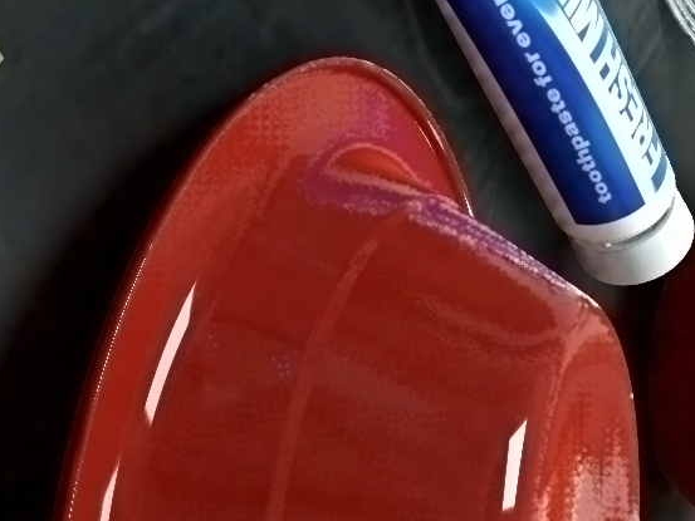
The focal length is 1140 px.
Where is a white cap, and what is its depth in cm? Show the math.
Location: (656, 247)
Edges: (584, 269), (692, 220)
Apparent size = sqrt((692 - 584)^2 + (269 - 220)^2) = 119 px
Physical size: about 3.1 cm
Distance = focal length * physical size / apparent size = 1140 * 3.1 / 119 = 29.7 cm
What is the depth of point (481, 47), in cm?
25.5
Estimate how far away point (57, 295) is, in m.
0.178
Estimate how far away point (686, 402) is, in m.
0.376
